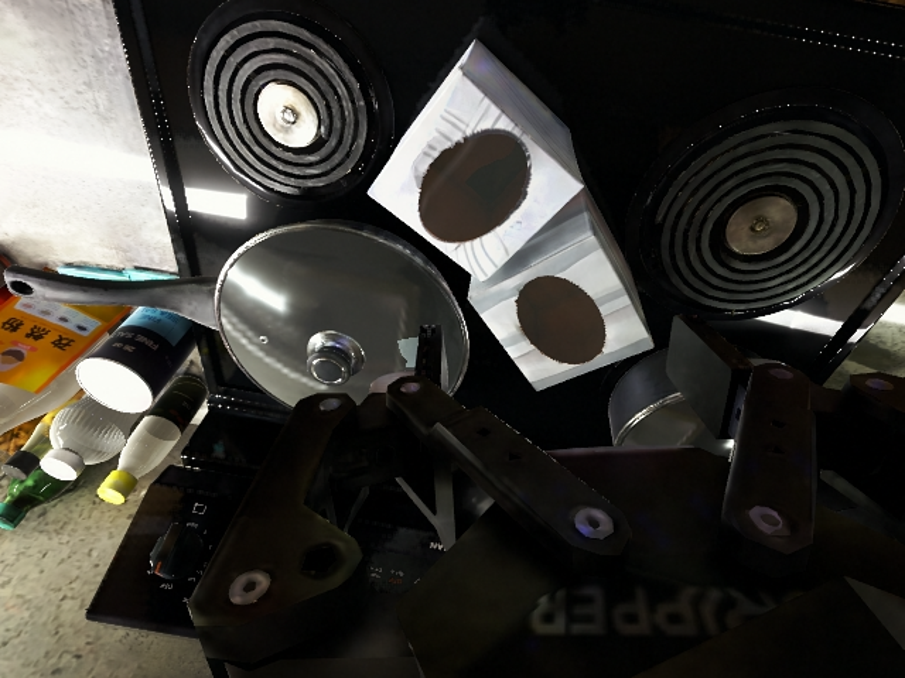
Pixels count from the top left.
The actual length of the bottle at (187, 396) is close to 16.0 cm.
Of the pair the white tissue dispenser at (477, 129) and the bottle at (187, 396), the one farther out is the bottle.
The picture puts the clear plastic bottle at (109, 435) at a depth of 60.5 cm.
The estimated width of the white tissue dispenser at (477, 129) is 11.5 cm.
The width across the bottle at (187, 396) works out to 5.4 cm.
